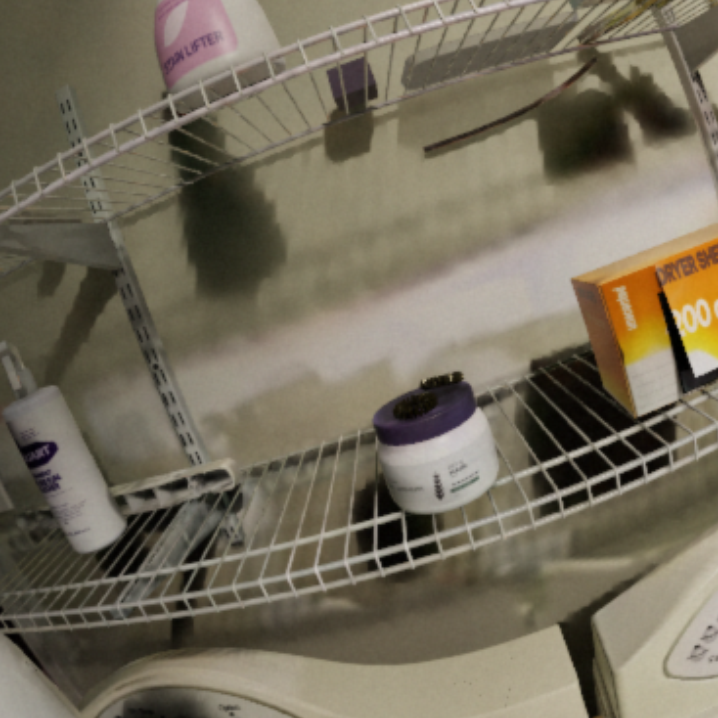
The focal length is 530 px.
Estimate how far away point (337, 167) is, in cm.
66.3
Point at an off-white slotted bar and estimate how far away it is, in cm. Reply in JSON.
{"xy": [196, 478], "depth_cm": 66.2}
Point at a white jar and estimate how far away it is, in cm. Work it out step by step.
Location: (417, 482)
Edges: (387, 486), (496, 448)
Size in pixels = √((496 - 387)² + (486 - 448)²) = 115 px
True size ≈ 9.6 cm
Depth = focal length × true size / size in pixels = 530 × 9.6 / 115 = 44.2 cm
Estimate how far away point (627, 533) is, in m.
0.72
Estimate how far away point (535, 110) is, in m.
0.62
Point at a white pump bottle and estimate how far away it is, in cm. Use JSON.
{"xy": [55, 464], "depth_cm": 55.2}
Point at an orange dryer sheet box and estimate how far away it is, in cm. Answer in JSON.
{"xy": [681, 288], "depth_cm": 37.2}
